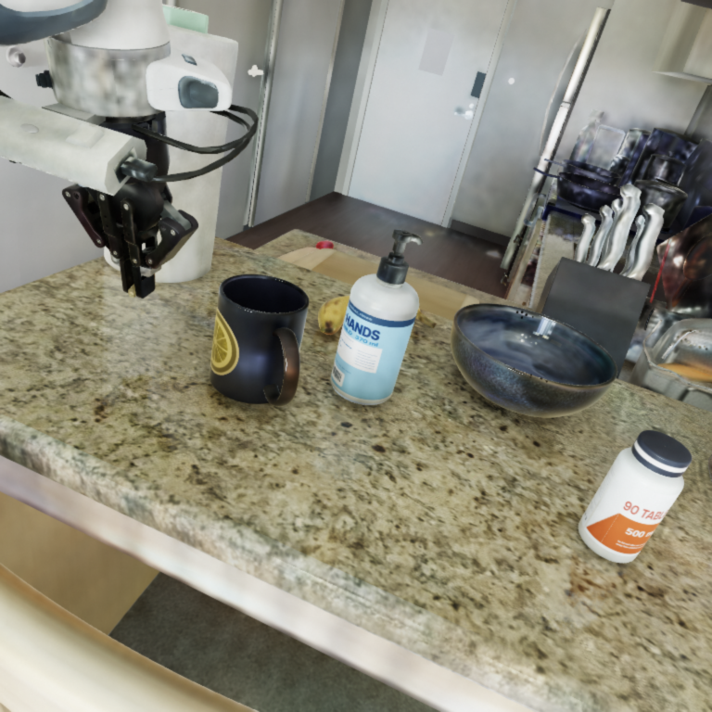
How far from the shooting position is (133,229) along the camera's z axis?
19.71 inches

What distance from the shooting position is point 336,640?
436 millimetres

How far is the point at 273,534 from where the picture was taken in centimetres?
41.6

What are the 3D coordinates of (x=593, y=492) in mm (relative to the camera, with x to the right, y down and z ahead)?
(227, 130, 543)

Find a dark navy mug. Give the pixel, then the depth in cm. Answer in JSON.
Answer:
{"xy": [273, 329], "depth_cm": 50.3}

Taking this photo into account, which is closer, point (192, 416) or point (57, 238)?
point (192, 416)

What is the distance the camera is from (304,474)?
1.565 ft

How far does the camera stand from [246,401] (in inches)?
21.21

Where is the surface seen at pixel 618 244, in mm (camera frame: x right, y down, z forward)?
(390, -166, 845)

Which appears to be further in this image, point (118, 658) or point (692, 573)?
point (692, 573)

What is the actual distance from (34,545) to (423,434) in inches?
22.28

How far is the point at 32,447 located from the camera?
44.4 cm

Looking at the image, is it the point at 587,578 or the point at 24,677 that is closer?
the point at 24,677

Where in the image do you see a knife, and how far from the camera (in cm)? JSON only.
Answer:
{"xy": [624, 215], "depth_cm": 84.6}

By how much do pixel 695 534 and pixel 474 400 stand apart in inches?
9.56

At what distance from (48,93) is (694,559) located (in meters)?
2.276

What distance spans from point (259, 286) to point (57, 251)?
204.6 centimetres

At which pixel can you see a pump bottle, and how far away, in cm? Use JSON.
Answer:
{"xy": [360, 366], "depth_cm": 55.4}

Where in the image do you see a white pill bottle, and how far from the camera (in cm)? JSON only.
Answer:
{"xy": [612, 528], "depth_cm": 45.5}

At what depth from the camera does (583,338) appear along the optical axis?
2.288ft

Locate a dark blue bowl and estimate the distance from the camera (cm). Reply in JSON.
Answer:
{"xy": [483, 346], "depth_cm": 72.3}

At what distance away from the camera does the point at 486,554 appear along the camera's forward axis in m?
0.445
